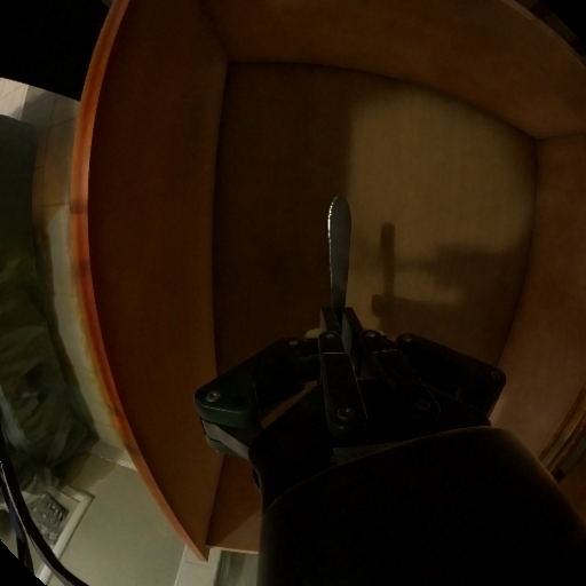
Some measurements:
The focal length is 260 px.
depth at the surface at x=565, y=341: 17.4 cm
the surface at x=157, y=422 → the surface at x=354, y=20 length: 29.7 cm
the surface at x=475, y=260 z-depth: 24.3 cm
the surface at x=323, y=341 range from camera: 12.0 cm
